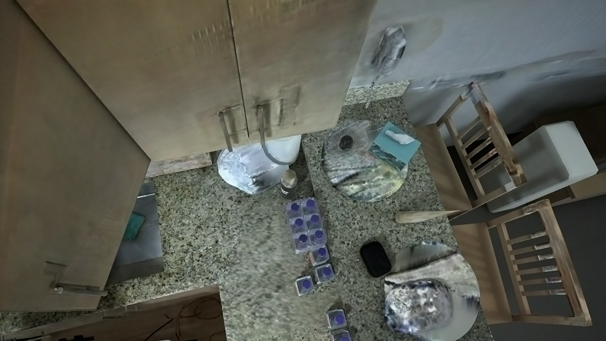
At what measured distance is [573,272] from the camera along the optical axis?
1417 mm

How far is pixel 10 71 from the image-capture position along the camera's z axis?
526mm

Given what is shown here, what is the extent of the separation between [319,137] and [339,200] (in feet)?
0.964

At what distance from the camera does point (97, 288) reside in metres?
0.911

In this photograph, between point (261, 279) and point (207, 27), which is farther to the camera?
point (261, 279)

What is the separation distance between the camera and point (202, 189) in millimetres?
1652

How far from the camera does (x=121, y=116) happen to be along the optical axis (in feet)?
2.665

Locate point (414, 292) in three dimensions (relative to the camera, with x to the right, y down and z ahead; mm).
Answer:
(414, 451, 1402)

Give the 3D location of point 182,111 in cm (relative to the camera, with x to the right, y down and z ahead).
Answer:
(-27.1, -13.4, 85.0)

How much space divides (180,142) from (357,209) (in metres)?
0.813

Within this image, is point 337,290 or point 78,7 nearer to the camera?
point 78,7

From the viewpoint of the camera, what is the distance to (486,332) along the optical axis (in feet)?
4.661

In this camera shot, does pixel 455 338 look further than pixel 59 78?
Yes

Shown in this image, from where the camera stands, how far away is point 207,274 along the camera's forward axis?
5.032ft

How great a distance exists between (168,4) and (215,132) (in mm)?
443

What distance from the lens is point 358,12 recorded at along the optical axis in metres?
0.681

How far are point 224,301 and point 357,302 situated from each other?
52.3 cm
